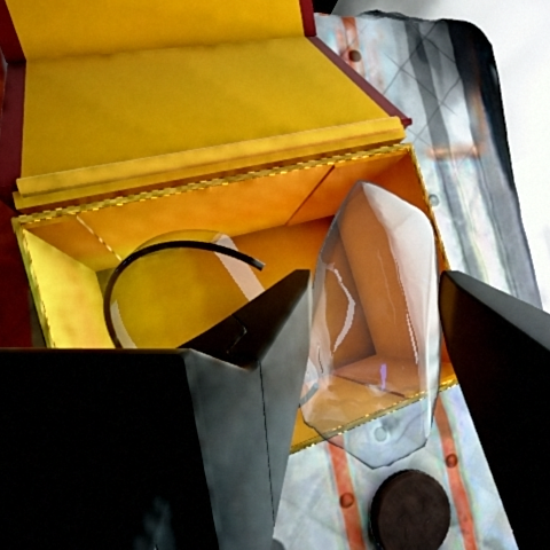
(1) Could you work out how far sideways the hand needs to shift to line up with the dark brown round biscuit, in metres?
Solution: right 0.036
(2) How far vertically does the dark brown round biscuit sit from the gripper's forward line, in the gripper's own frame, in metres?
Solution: down 0.169
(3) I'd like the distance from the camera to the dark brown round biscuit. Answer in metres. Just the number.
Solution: 0.239
